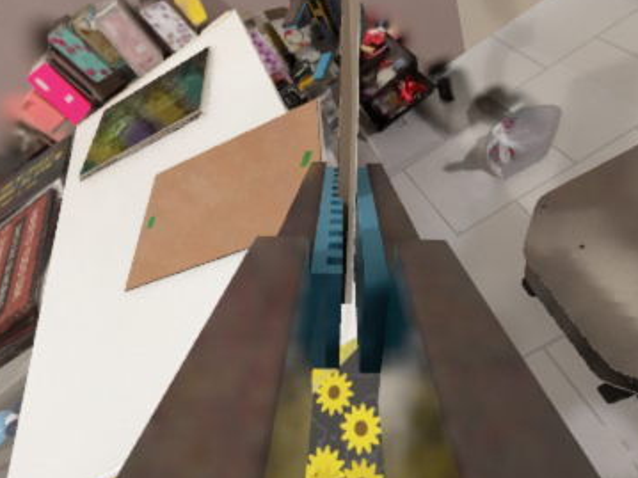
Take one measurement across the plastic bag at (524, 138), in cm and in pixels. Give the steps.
True span ≈ 20.8 cm
Edge pixels: (504, 118), (543, 157)
Span in pixels = √((543 - 504)² + (157 - 118)²) = 55 px
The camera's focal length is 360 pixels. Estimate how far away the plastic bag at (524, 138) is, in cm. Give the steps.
Distance from the camera = focal length × true span / span in pixels = 360 × 20.8 / 55 = 136.1 cm
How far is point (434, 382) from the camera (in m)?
0.023
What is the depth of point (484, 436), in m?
0.019
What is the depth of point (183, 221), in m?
0.475
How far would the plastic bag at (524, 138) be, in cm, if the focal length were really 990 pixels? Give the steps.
Distance from the camera = focal length × true span / span in pixels = 990 × 20.8 / 55 = 374.4 cm
